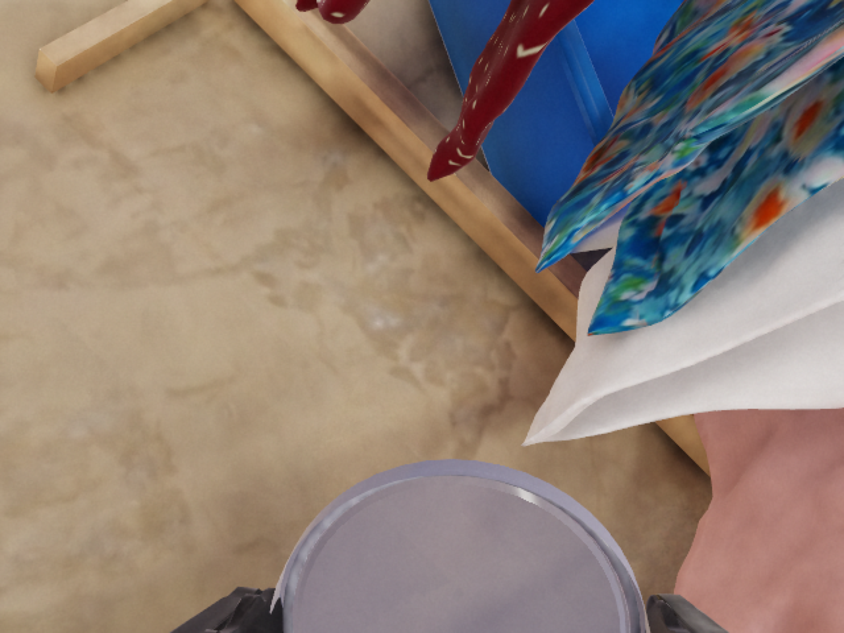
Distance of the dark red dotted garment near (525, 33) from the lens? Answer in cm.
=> 21.7
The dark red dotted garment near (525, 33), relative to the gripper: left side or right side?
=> right
